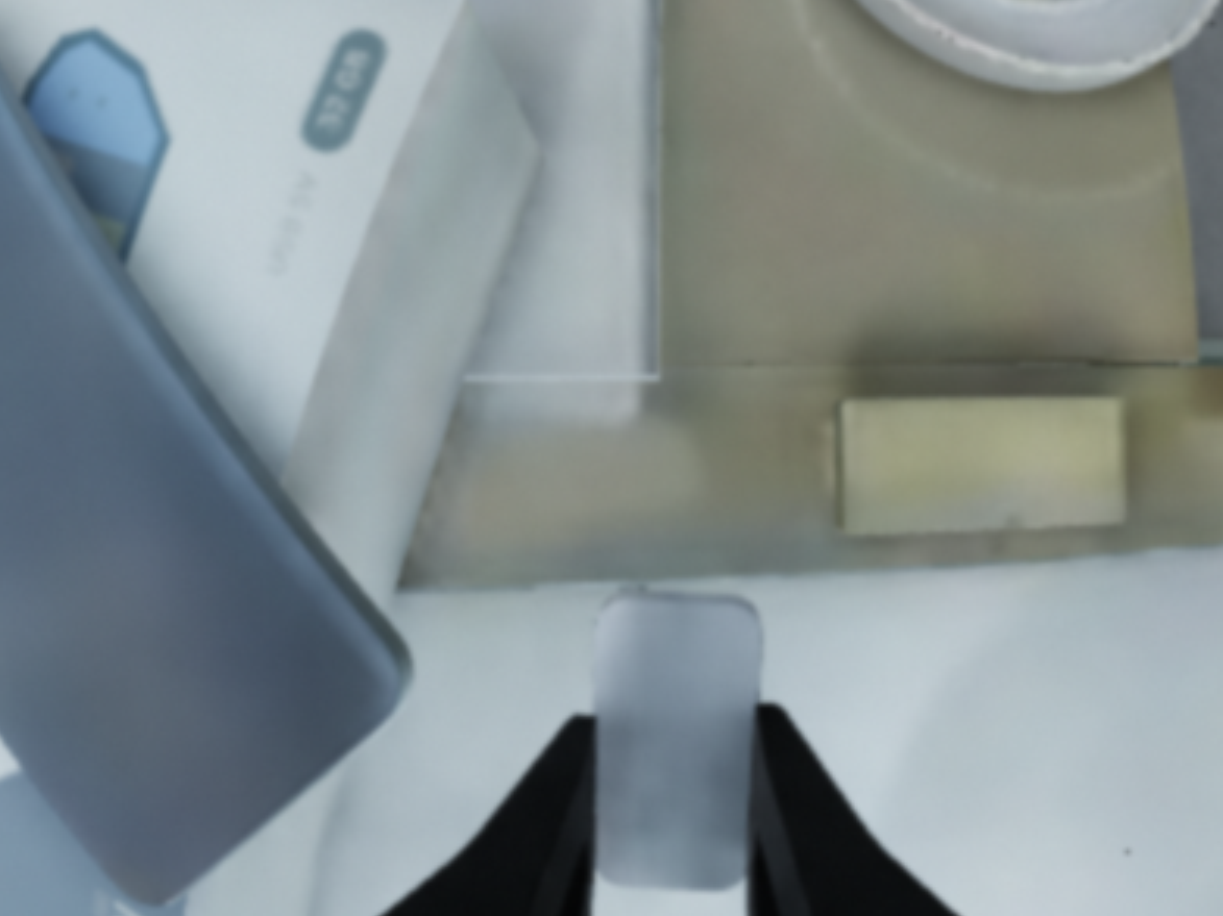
- the small grey rectangular block at <702, 673> range from camera: 10.6 centimetres
- the yellow-tan rectangular block at <893, 445>_width: 3.3 centimetres
